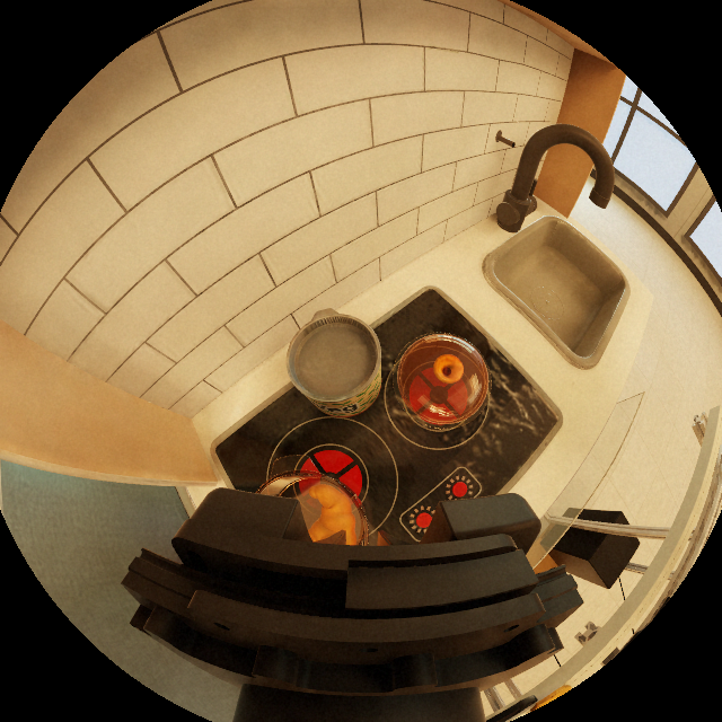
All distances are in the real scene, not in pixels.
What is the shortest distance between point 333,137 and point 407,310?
0.555 feet

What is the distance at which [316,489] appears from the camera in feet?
0.594

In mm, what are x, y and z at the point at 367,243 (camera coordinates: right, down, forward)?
(5, -102, 217)

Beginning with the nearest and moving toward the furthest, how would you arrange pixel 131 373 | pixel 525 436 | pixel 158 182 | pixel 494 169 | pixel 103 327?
1. pixel 158 182
2. pixel 103 327
3. pixel 131 373
4. pixel 525 436
5. pixel 494 169

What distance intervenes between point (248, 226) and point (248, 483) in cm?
19.8

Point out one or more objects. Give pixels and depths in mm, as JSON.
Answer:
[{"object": "clear pot lid", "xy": [422, 385], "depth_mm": 207}, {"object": "tap spout", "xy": [601, 188], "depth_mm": 163}]

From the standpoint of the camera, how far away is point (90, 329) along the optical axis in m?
0.101

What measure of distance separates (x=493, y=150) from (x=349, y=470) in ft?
1.145

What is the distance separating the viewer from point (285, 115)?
0.308 feet

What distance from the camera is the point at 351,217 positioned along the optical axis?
18.3 cm

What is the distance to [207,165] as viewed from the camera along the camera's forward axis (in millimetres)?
92

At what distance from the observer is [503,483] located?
0.599 ft

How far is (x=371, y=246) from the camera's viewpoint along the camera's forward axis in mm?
224

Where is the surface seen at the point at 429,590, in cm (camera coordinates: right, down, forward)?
(1.0, 3.2, 2.7)

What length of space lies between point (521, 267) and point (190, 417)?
483mm

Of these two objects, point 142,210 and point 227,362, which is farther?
point 227,362

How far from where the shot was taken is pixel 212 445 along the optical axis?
21.5cm
